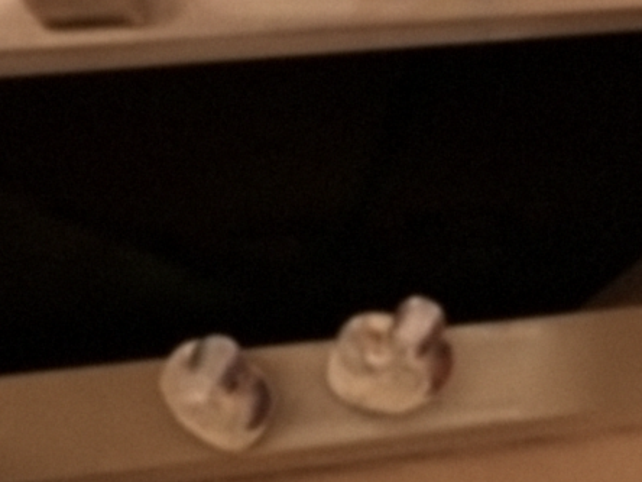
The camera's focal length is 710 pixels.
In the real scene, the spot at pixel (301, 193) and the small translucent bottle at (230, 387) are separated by 14.5 cm, point to point.
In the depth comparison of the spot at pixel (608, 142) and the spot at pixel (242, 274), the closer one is the spot at pixel (608, 142).
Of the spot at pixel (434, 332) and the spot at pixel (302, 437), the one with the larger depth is the spot at pixel (302, 437).
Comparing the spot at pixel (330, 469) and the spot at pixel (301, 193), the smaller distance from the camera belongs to the spot at pixel (301, 193).
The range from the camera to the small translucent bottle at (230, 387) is 48.6 cm.
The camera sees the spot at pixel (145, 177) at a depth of 45.1 cm.
